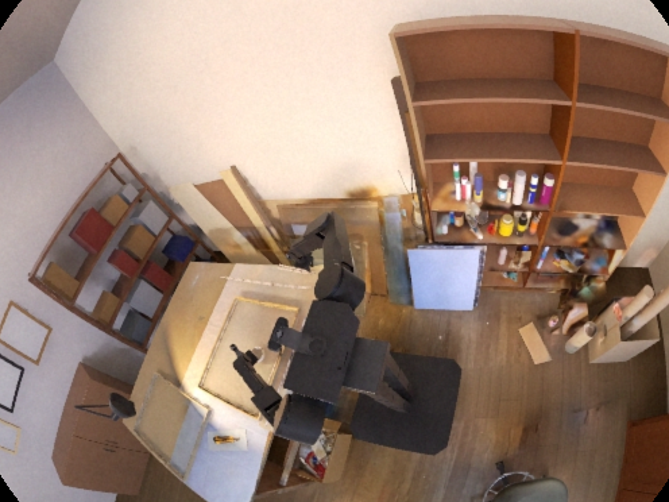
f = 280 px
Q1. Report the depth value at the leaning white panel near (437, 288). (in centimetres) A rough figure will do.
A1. approx. 184 cm

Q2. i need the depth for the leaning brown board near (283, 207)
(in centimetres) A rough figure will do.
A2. approx. 216 cm

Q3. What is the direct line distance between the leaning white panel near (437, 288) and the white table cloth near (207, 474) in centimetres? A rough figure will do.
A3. approx. 183 cm

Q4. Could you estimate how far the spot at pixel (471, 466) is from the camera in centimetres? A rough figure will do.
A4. approx. 122 cm

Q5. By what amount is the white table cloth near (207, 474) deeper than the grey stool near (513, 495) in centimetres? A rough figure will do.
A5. approx. 26 cm

